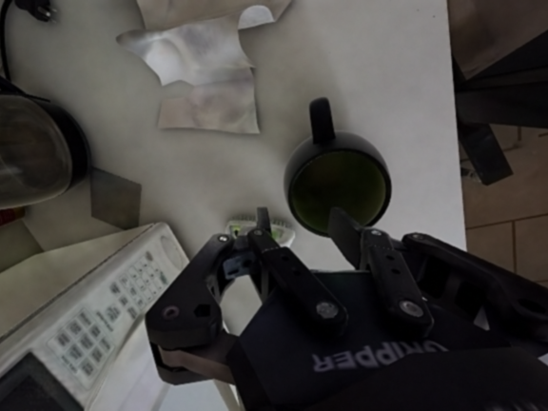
Input: Distance to the point at (114,184) exceeds distance to the black mug at pixel (366,175) by how much in cm?
Output: 6.7cm
Input: Distance to the dark flat square at pixel (110,205) exceeds distance to the point at (435,301) by how much in cm?
Output: 26.2cm
Input: Distance to the point at (474,50) exceeds distance to the point at (272,341) by how much in cm?
Output: 81.3cm
Input: Distance to the point at (374,10) exceeds distance to the point at (273,324) by how much in cm?
Output: 18.3cm
Input: the camera and the point at (163,331) more than 4cm apart? (yes/no)
Output: Yes
Input: How far apart are the dark flat square at pixel (110,205) and the black mug at pixel (366,175) in real space, point to point in cm?
Output: 42.9cm
